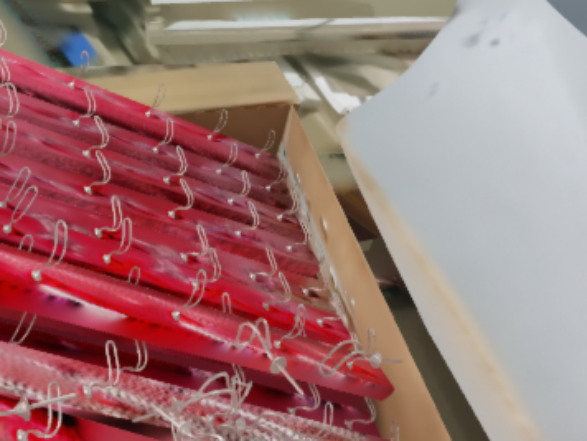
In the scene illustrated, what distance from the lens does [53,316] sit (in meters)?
0.425

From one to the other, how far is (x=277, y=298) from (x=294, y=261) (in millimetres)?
99

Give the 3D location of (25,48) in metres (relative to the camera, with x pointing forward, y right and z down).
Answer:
(0.981, -0.381, -0.245)

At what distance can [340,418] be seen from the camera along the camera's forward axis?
0.661m

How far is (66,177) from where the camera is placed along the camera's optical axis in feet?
2.011

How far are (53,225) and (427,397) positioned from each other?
33.1 centimetres

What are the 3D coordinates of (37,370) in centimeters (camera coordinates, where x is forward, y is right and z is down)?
(41.3, -15.5, 9.1)

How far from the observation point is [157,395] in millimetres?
475

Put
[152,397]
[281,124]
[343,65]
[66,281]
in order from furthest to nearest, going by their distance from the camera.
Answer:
1. [343,65]
2. [281,124]
3. [152,397]
4. [66,281]

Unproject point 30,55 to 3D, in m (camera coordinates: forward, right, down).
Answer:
(0.986, -0.376, -0.237)

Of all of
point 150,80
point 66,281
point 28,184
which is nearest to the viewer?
point 66,281

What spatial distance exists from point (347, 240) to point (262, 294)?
4.36 inches

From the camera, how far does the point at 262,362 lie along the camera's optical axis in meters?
0.546

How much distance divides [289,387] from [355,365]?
0.222 ft

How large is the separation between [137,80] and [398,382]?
475mm

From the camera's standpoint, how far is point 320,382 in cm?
59.7

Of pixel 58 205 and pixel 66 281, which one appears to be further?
pixel 58 205

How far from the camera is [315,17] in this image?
1077 mm

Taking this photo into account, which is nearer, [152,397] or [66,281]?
[66,281]

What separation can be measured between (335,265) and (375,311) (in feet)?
0.359

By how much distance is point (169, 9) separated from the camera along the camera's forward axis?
3.331 feet

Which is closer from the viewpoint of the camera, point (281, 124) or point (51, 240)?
point (51, 240)

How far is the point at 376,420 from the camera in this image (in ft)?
2.313
